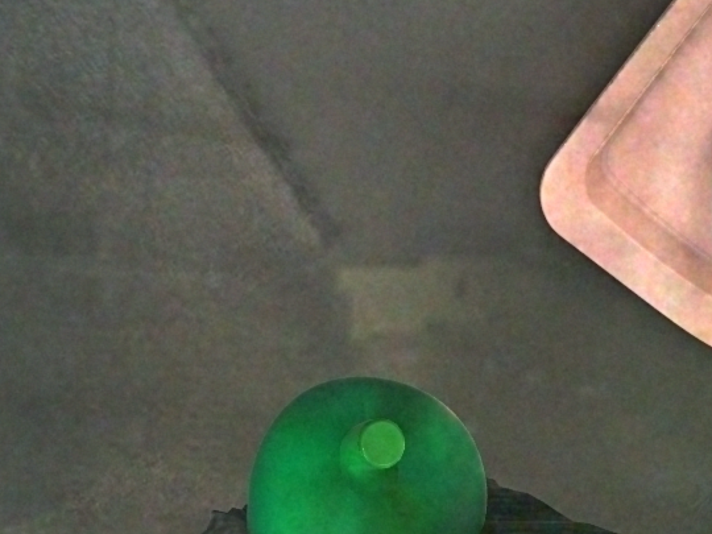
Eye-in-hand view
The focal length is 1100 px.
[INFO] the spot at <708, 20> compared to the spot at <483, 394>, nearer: The spot at <708, 20>
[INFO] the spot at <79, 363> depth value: 13.8 in
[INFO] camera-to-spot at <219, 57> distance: 11.7 in
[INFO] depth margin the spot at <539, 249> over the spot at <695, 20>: 1.9 in
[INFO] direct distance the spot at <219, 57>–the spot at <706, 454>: 8.0 in
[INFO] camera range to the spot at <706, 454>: 14.4 in
